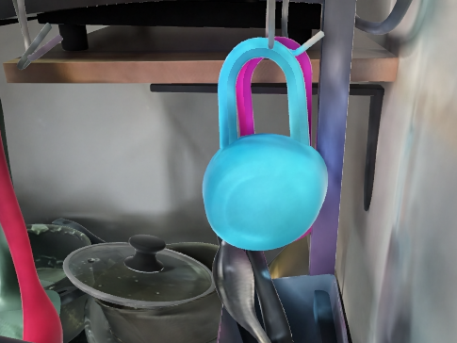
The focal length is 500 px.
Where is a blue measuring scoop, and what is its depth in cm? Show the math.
Pixel: (252, 212)
Edges: (254, 250), (286, 47)
Span in pixels = √((286 - 254)² + (250 - 47)²) = 206 px
True span ≈ 11.4 cm
Distance = focal length × true span / span in pixels = 500 × 11.4 / 206 = 27.7 cm
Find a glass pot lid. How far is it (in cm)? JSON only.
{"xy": [146, 274], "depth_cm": 59.2}
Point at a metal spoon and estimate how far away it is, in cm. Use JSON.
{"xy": [237, 269], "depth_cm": 33.6}
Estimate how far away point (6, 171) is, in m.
0.291
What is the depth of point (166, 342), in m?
0.572
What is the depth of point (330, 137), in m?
0.303
